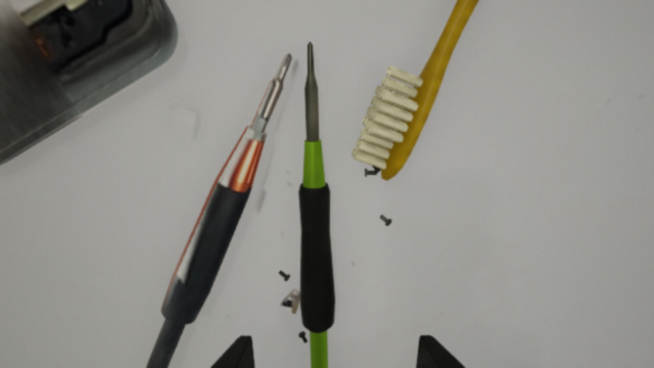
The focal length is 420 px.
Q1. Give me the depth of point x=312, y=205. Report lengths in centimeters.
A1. 11.7 cm

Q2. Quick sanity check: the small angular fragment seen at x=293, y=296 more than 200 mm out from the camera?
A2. nope

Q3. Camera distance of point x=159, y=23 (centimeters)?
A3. 10.4 cm

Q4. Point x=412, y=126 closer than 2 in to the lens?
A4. nope

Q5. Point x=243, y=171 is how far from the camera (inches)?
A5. 4.4 in

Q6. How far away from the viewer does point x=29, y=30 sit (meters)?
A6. 0.108 m

